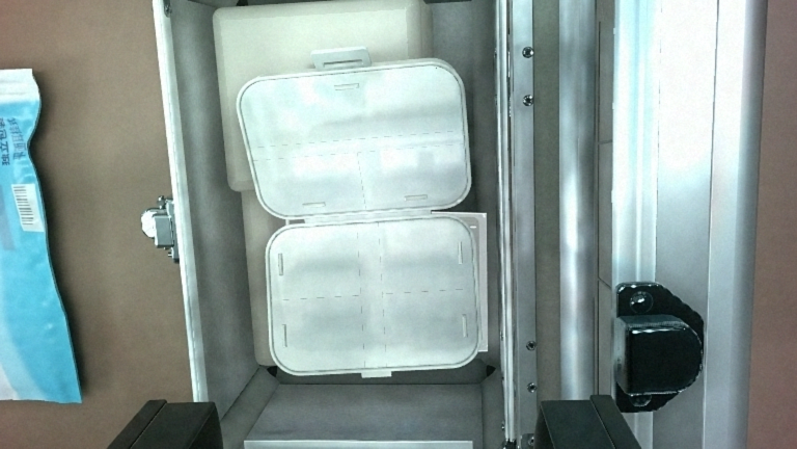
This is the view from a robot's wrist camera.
- Quick check: fingertips to point x=193, y=45, along the approach axis, how far? Use cm. Leave out the unit.
= 22.7
- Which would be closer to the fingertips, point x=444, y=411 or point x=557, y=183?
= point x=557, y=183
- find the forward offset of the white open case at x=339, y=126 from the fingertips along the gripper's axis
Use cm. Leave out the unit.
= 20.0
- How much left-right adjustment before the fingers are lined up with the white open case? Use cm.
= left 3.4
- State the up/down offset of the white open case from the gripper's pointing line in the tool frame. Use cm.
= up 5.5
- By how much, and which way, is point x=193, y=45 off to the side of the gripper? Use cm.
= left 11.1
